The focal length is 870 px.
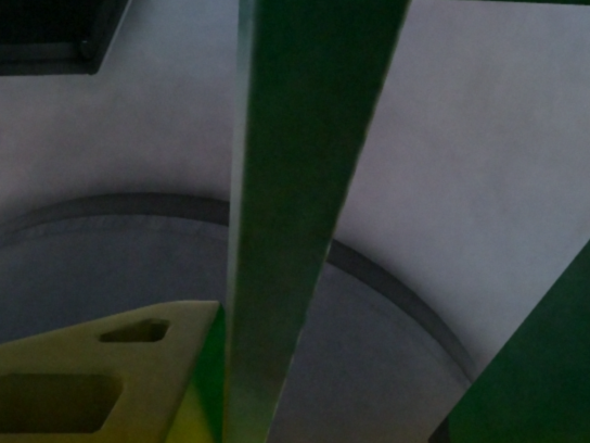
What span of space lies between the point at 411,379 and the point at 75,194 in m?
0.124

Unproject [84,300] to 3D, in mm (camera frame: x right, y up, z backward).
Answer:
(-55, -21, -229)

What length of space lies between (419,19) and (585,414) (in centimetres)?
18.1

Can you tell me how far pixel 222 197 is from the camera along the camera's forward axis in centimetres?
27.8

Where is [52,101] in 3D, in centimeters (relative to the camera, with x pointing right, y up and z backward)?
(-7.5, 3.7, -27.0)

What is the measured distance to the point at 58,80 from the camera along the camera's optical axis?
0.266 meters

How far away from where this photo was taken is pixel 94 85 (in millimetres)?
265

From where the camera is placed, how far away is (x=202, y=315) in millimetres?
74

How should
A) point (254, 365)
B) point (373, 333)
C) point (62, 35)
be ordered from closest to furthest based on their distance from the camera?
point (254, 365), point (62, 35), point (373, 333)

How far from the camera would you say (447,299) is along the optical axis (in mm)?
286

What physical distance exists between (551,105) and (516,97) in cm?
1.0

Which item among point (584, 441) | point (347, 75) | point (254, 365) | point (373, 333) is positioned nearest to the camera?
point (347, 75)

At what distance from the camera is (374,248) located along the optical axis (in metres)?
0.280

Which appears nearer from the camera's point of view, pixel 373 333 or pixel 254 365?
pixel 254 365

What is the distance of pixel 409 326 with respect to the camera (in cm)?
26.7

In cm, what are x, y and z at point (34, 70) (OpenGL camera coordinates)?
(-6.6, 3.8, -22.0)

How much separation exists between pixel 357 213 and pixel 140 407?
222 millimetres

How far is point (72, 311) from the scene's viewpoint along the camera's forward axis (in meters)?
0.225

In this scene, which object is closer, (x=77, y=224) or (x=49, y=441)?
(x=49, y=441)

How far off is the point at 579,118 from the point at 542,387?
176 mm

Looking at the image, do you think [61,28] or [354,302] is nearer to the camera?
[61,28]

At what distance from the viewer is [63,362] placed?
0.204 ft

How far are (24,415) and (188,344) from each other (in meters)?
0.013
